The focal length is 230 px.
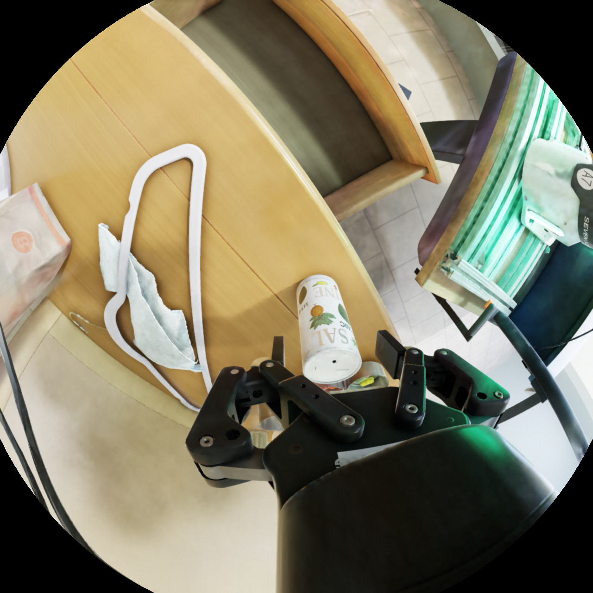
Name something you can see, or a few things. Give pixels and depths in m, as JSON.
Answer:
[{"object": "white hanger", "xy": [168, 158], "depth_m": 0.134}, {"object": "white cylindrical container", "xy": [333, 344], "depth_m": 0.142}, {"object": "pale blue cloth", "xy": [157, 336], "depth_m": 0.215}]

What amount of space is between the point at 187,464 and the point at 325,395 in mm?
399

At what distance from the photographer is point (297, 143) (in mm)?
337

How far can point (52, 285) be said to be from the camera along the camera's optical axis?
0.629 ft

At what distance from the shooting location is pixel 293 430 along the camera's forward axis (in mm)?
73

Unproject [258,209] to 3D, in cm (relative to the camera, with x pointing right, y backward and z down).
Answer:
(-3.0, -17.2, -7.0)

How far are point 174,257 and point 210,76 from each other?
0.534ft

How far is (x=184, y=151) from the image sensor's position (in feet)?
0.435

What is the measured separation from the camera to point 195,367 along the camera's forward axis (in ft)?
0.930

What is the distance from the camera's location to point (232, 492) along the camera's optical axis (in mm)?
330

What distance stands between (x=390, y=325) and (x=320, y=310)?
136 millimetres

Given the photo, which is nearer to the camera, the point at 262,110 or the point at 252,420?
the point at 262,110

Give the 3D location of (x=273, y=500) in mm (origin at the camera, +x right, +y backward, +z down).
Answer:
(-56, -392, 495)

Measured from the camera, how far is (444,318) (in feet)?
4.992

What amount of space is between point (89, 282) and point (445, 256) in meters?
0.519

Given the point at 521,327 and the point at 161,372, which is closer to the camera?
the point at 161,372

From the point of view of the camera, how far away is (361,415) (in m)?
0.078
